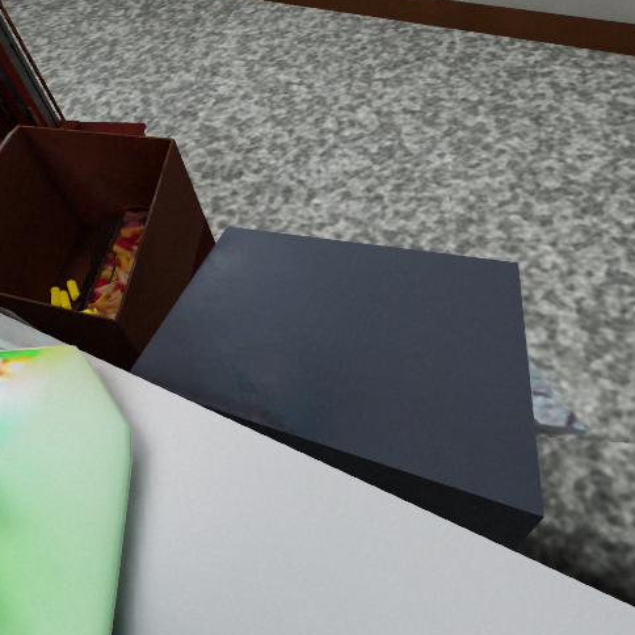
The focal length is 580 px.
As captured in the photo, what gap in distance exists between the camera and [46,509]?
40.6 centimetres

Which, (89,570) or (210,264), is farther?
(210,264)

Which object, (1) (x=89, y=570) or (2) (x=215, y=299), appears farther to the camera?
(2) (x=215, y=299)

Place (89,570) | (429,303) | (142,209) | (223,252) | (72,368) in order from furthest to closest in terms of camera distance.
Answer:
(142,209), (223,252), (429,303), (72,368), (89,570)

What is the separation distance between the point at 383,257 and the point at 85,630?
569mm

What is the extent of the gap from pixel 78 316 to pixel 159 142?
39.7 cm

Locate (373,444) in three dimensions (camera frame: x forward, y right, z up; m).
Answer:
(0.623, 0.061, -0.137)

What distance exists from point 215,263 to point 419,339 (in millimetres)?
317

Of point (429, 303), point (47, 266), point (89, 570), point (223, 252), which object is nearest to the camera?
point (89, 570)

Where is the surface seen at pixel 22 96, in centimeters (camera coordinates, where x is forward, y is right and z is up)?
(153.9, -74.5, 55.9)

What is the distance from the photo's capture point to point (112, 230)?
3.843 feet

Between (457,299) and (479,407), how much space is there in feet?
0.52

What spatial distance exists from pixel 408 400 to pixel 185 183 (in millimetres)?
671

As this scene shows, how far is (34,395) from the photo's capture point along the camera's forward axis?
469 millimetres

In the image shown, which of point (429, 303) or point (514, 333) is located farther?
point (429, 303)

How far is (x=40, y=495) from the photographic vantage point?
0.41 metres

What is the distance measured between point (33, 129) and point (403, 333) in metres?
0.78

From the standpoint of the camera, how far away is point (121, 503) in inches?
16.33

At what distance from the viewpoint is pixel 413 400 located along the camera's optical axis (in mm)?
650

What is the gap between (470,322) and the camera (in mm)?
707

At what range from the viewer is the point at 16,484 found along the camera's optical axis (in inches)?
16.49

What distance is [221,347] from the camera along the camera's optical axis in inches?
29.13

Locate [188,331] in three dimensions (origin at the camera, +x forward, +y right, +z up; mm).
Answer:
(765, -167, -18)
